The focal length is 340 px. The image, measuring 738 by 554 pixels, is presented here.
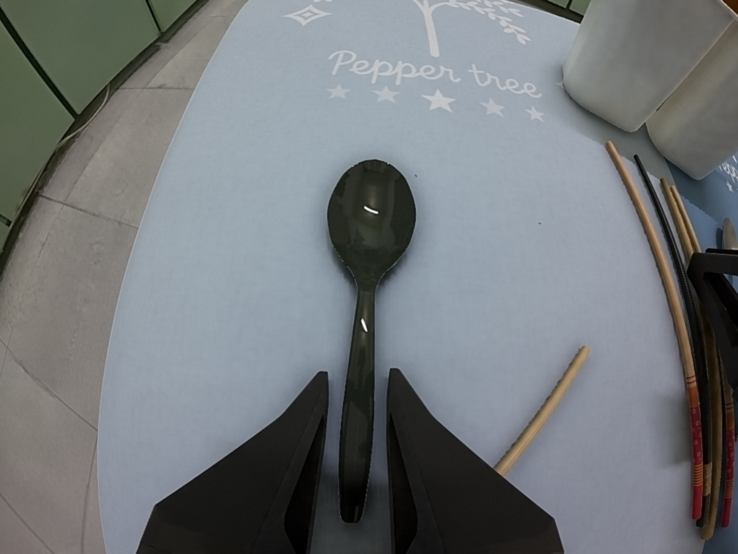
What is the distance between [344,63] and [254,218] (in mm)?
113

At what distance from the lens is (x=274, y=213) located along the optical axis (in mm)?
138

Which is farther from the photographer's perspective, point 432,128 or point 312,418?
point 432,128

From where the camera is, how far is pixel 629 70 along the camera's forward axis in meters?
0.13

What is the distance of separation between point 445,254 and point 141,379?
0.451ft

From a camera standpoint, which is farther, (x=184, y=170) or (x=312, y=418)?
(x=184, y=170)

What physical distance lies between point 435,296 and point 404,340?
0.02 metres

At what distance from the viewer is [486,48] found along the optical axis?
0.18 metres

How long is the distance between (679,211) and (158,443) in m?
0.31

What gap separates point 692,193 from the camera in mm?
158

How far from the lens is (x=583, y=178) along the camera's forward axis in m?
0.15

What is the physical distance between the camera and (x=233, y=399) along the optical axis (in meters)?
0.11

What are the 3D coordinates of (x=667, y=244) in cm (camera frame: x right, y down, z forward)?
(17.6, -1.9, 14.2)

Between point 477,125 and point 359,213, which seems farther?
point 477,125

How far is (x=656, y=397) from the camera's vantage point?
11.5 cm

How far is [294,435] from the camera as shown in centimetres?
6.8

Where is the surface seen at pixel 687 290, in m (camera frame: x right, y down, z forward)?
(0.178, 0.007, 0.127)
